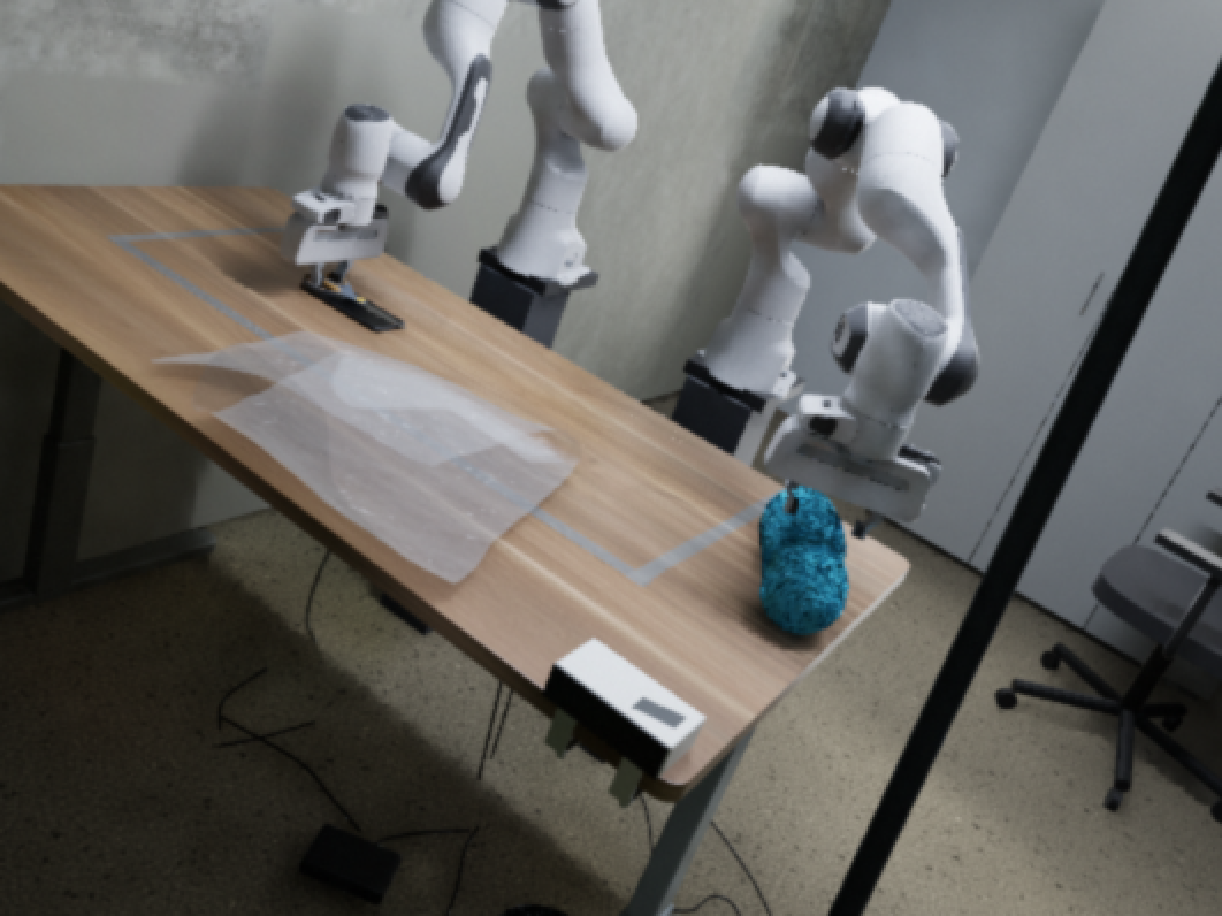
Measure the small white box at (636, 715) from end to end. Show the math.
Real size ≈ 14.8 cm
Opposite edges: (561, 659), (685, 752)
Apparent size = √((685 - 561)² + (752 - 659)²) = 155 px
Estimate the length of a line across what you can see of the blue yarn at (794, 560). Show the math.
Real size ≈ 10.2 cm
Opposite edges: (761, 560), (844, 560)
Apparent size = 844 - 761 = 83 px
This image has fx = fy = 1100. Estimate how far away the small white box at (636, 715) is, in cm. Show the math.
Depth = focal length · real size / apparent size = 1100 · 14.8 / 155 = 105.0 cm
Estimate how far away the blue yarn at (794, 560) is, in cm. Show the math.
Depth = focal length · real size / apparent size = 1100 · 10.2 / 83 = 135.2 cm
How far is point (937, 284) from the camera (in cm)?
143.8
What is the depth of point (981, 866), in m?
2.408
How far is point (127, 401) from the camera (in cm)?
220.4
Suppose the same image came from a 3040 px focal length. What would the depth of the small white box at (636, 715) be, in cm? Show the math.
Depth = focal length · real size / apparent size = 3040 · 14.8 / 155 = 290.3 cm
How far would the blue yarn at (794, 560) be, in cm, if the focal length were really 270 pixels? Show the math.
Depth = focal length · real size / apparent size = 270 · 10.2 / 83 = 33.2 cm
